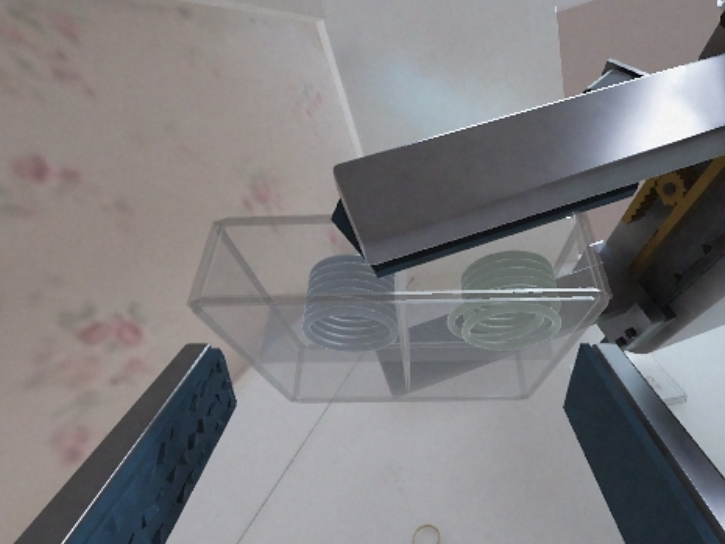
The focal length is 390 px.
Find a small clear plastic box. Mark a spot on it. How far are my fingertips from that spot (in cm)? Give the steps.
Where the fingertips would meet: pixel (402, 377), depth ≈ 9.4 cm
Small clear plastic box: pixel (535, 279), depth ≈ 6.5 cm
Forward = object depth − fingertip depth = 6.5 − 9.4 = -2.9 cm
Right of the fingertips ≈ 2.3 cm
Down from the fingertips ≈ -2.2 cm
Total distance = √(forward² + right² + down²) = √((-2.9)² + 2.3² + (-2.2)²) = 4.3 cm
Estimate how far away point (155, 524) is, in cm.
6.6
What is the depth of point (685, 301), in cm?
13.5
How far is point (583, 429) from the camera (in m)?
0.087
